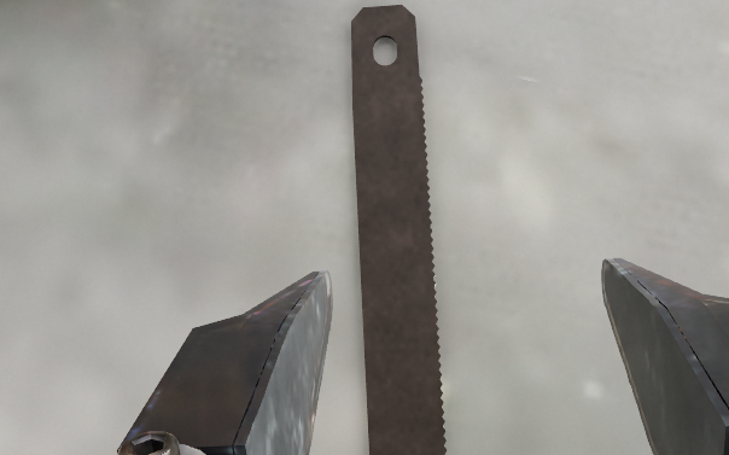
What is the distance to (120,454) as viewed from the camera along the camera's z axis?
7.0 centimetres

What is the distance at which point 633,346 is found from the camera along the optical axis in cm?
11.1

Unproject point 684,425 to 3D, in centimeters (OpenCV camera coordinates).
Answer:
(3.6, 2.2, 8.7)

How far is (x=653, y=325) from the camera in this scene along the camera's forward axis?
0.325 feet

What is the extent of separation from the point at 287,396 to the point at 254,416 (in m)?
0.016

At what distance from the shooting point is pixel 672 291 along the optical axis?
0.105m

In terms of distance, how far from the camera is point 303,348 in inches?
4.29

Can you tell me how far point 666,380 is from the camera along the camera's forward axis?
9.4 centimetres

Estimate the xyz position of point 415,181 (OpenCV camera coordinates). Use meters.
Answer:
(0.018, -0.016, 0.274)

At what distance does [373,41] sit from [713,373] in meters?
0.222

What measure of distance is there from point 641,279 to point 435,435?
15.6cm

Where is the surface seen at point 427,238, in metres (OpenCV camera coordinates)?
(0.022, 0.004, 0.270)

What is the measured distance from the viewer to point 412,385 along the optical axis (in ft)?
0.854

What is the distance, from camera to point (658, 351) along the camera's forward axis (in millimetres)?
97

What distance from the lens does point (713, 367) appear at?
8.3cm
